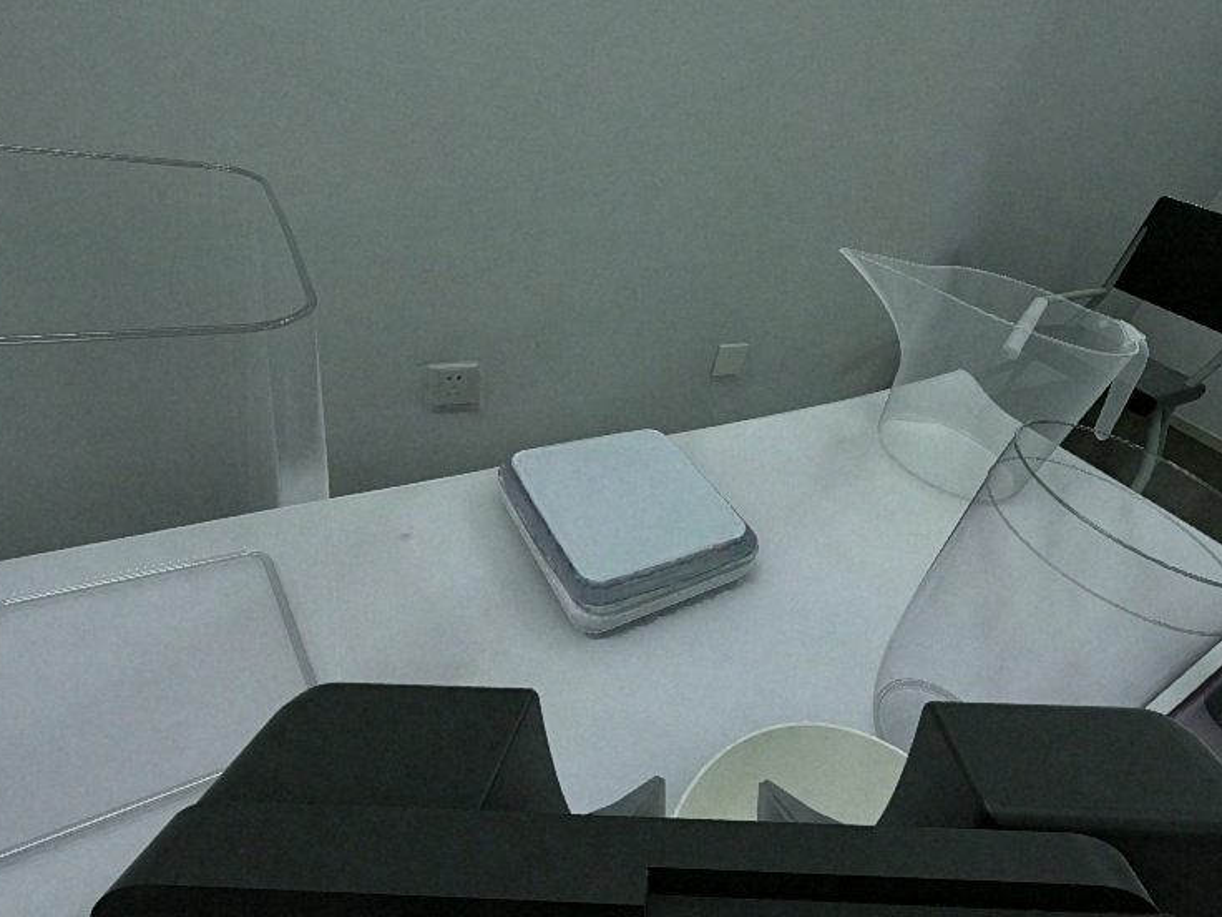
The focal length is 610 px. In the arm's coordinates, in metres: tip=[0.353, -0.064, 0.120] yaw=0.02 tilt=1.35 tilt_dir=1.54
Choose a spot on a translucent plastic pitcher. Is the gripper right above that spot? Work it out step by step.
Translucent plastic pitcher: at (955, 381)
Where the gripper would land: (662, 891)
Offset right in the image ≈ 0.177 m
Offset up in the image ≈ 0.316 m
Image right, in the arm's axes = (cos(yaw), sin(yaw)) = (cos(0.02), sin(0.02)) = (1.000, 0.020)
Image up, in the arm's axes = (-sin(yaw), cos(yaw)) = (-0.020, 1.000)
Move = offset right × image right + offset up × image up = 0.177 × (1.000, 0.020) + 0.316 × (-0.020, 1.000) = (0.171, 0.320) m
New position = tip + move = (0.353, -0.064) + (0.171, 0.320) = (0.524, 0.256) m
Length of the move = √(0.171² + 0.320²) = 0.363 m
Lined up (within 0.02 m)? 0.363 ≥ 0.02, so no
